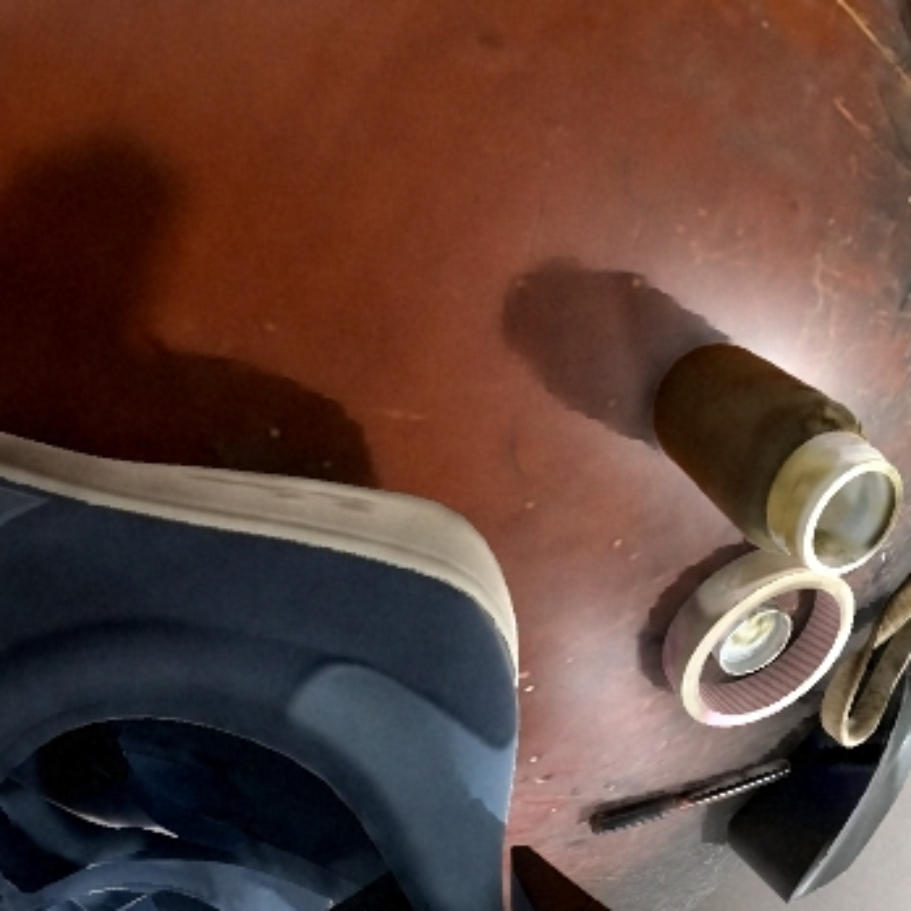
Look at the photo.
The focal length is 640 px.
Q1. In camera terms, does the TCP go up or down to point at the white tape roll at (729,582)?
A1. Up, as the camera sees it.

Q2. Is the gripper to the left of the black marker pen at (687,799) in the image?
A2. Yep.

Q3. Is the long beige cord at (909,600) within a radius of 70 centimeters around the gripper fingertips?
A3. Yep.

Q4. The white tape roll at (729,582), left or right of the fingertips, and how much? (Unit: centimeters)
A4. Roughly 10.2 centimeters to the right for the white tape roll at (729,582).

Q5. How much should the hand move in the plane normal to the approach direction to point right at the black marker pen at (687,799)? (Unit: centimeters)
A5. The in-plane displacement from the gripper axis to the black marker pen at (687,799) amounts to 11.5 centimeters to the right and 12.5 centimeters down.

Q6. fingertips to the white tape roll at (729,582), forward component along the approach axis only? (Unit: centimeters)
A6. About 13.4 centimeters.

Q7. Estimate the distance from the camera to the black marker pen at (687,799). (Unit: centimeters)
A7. Estimated at 31.2 centimeters.

